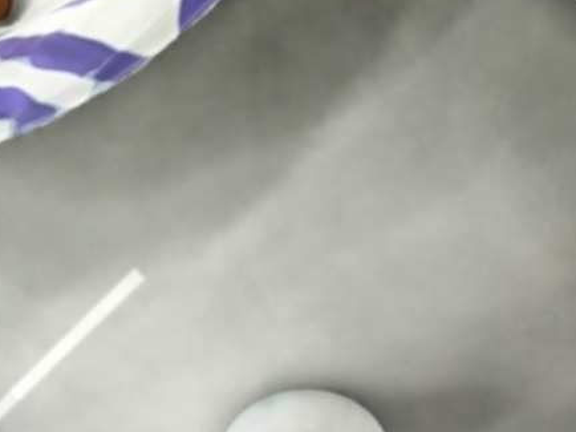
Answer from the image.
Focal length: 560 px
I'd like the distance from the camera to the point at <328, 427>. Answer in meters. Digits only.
0.092

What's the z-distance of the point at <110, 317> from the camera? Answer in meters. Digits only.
0.107

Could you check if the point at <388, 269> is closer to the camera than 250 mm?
Yes.

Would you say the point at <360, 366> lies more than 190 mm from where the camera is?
No.

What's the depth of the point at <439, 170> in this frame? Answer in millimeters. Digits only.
102

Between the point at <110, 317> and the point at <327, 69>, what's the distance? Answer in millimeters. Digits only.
63

